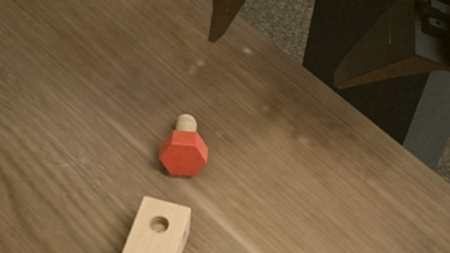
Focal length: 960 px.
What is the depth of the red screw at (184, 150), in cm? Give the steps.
Real size ≈ 2.9 cm
Endpoints: (170, 174), (197, 131)
Size in the image = sqrt((197 - 170)^2 + (174 - 131)^2) = 51 px
Distance from the camera = focal length * real size / size in the image = 960 * 2.9 / 51 = 54.6 cm
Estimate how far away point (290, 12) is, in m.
1.66
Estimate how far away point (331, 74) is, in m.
1.01
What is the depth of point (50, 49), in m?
0.60
